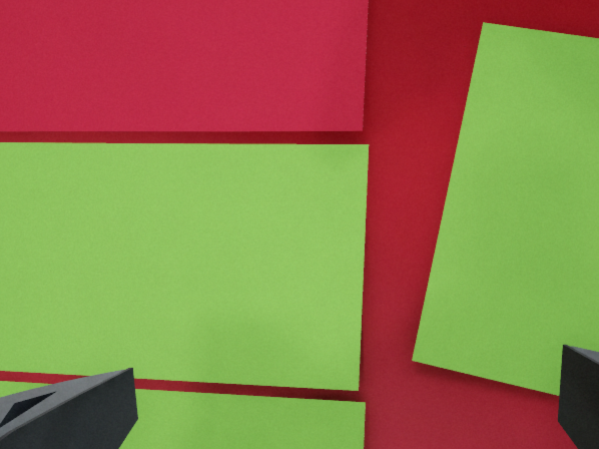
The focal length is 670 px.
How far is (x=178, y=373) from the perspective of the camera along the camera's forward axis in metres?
0.194

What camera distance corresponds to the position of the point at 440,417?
18.2cm

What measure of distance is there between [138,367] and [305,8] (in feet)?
0.412

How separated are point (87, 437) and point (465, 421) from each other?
0.359 ft

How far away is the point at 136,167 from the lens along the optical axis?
0.214 metres

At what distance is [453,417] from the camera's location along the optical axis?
7.15 inches

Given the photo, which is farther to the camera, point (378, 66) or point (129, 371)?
point (378, 66)

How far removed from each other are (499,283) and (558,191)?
1.28 inches

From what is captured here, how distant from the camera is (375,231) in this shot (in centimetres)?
19.9

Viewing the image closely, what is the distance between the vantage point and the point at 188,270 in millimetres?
202

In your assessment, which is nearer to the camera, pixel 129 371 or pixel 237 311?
pixel 129 371

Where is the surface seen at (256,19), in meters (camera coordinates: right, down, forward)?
(-0.014, -0.068, 0.222)

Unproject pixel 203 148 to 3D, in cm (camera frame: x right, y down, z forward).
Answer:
(-3.0, -2.4, 21.3)

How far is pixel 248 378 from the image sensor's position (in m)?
0.190

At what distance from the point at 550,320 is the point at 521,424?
3.0 centimetres

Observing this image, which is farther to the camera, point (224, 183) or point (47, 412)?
point (224, 183)

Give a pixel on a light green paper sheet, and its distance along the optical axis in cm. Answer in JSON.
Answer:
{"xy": [111, 279], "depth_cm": 20.5}

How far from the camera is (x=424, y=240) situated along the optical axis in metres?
0.196
